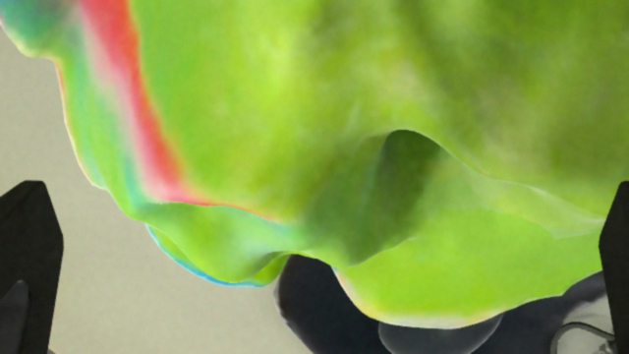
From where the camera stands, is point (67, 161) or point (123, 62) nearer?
point (123, 62)

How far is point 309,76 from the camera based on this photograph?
0.195 metres

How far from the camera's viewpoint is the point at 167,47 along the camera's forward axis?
0.226 meters

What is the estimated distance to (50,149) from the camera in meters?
0.429

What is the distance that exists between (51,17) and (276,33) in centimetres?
11.6

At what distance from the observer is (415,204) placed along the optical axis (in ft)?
0.912

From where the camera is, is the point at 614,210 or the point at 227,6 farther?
the point at 227,6

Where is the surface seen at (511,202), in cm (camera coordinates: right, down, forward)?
(7.4, 0.9, 27.7)

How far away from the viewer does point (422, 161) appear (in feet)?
0.955

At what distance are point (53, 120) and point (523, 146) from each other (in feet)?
0.938

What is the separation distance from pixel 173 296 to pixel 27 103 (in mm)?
165

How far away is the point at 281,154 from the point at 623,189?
107 mm

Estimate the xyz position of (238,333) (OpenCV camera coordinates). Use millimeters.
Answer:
(-53, 109, 514)

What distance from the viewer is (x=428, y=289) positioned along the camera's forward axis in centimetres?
30.3

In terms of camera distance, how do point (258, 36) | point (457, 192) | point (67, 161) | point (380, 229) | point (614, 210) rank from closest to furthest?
point (614, 210) → point (258, 36) → point (380, 229) → point (457, 192) → point (67, 161)

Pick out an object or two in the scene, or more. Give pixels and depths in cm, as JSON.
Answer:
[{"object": "black cord", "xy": [556, 335], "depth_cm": 43.3}]

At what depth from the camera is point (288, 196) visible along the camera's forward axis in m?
0.204

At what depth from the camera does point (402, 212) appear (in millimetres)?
272
